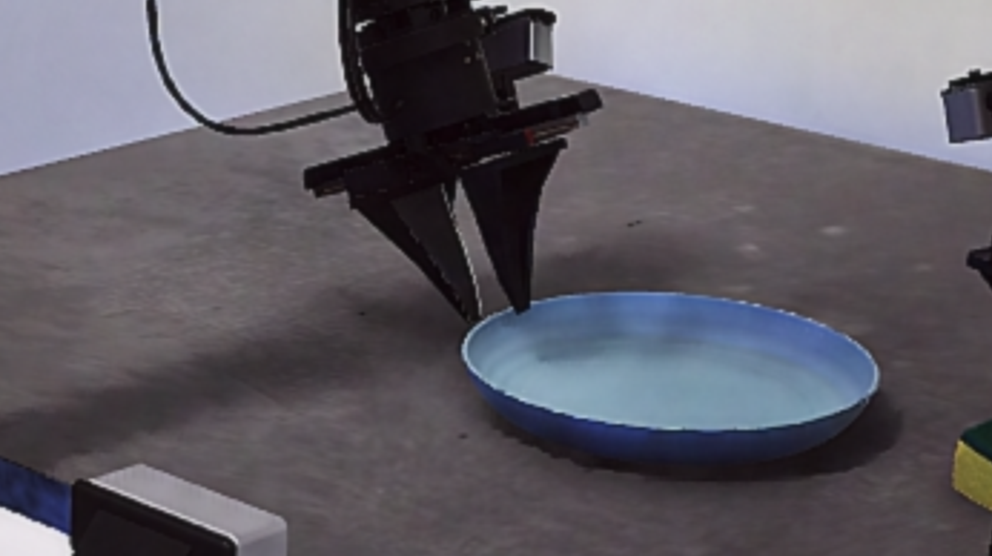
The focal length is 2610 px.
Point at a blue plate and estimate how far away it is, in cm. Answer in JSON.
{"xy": [778, 362], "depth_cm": 130.3}
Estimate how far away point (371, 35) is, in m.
1.256
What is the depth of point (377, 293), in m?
1.402
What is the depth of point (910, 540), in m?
1.114
